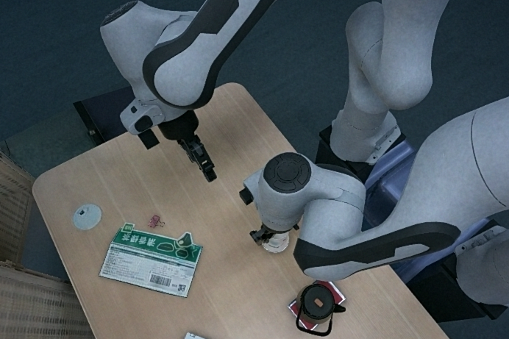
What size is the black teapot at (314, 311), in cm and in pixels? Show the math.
True size ≈ 11.3 cm
Opposite edges: (302, 330), (330, 289)
Apparent size = √((330 - 302)² + (330 - 289)²) = 50 px
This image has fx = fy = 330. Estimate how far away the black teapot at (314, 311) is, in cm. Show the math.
Depth = focal length × true size / apparent size = 330 × 11.3 / 50 = 74.6 cm
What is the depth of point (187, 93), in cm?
46.2
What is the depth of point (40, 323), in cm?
77.3
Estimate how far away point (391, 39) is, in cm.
60.2
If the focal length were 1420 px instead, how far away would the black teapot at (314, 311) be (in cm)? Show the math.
Depth = focal length × true size / apparent size = 1420 × 11.3 / 50 = 320.9 cm
